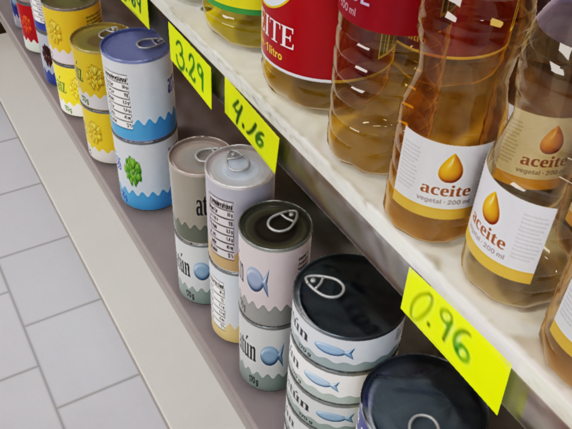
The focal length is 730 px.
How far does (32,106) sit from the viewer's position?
5.363ft

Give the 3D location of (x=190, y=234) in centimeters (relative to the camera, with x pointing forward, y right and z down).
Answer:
(69.7, -9.1, 1.9)

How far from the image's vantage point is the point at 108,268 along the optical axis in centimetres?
126.6

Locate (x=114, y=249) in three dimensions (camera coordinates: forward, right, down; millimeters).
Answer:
(1301, -304, 63)

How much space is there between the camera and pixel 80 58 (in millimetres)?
840

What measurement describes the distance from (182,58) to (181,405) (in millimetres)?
669

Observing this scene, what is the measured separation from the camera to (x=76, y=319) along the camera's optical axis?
1.343 m

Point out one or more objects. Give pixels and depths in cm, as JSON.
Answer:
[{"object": "tall fish tin", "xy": [280, 255], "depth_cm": 56.6}, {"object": "tuna tin", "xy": [305, 368], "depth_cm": 53.2}]

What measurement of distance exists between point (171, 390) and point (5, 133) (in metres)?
0.971

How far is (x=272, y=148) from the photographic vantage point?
437 mm

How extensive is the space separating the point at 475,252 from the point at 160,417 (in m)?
0.981

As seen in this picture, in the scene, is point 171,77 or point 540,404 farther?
point 171,77

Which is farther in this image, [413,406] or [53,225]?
[53,225]

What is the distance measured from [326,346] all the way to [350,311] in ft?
0.101

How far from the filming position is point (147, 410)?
1.204 meters

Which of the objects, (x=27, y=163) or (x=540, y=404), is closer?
(x=540, y=404)

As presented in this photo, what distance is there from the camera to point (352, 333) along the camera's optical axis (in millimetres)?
497

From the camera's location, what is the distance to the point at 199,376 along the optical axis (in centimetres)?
110.2
